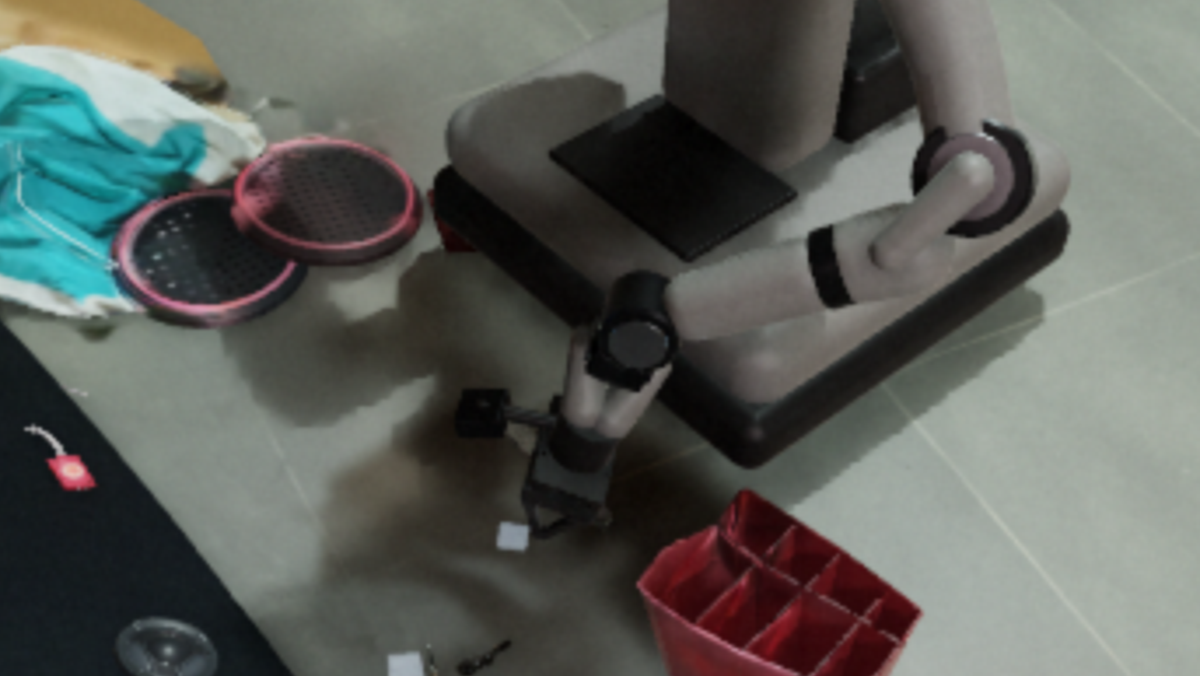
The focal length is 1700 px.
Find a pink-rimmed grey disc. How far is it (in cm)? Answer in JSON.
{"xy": [267, 204], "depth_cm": 183.3}
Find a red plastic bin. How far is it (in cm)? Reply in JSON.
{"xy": [820, 649], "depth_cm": 146.8}
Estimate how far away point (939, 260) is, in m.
1.26
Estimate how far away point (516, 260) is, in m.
1.72
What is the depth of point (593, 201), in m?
1.62
